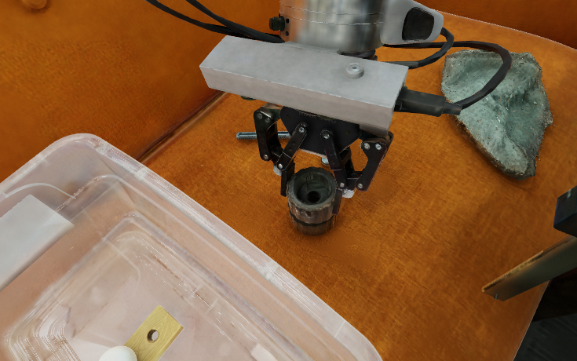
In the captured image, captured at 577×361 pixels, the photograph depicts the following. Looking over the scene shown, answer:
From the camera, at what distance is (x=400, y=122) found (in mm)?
477

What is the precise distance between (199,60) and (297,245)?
1.032ft

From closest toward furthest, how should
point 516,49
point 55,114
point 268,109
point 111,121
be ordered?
point 268,109 < point 55,114 < point 111,121 < point 516,49

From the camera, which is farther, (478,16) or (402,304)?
(478,16)

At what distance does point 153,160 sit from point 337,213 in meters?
0.32

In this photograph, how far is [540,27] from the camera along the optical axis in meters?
0.55

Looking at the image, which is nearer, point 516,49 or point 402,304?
point 402,304

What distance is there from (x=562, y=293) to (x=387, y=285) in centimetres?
22.9

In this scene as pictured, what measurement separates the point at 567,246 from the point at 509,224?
0.782ft

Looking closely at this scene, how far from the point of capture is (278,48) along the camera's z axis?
220 mm

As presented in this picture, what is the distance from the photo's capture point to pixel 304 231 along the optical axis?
1.294ft

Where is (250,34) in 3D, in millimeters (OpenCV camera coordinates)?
(-34, -133, 295)

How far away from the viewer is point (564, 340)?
69.5cm

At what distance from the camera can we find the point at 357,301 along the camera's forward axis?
1.165 feet

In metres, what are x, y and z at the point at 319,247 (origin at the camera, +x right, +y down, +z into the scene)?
(0.037, 0.082, 0.392)

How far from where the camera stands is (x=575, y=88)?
48.2 centimetres

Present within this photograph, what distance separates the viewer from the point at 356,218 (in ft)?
1.33
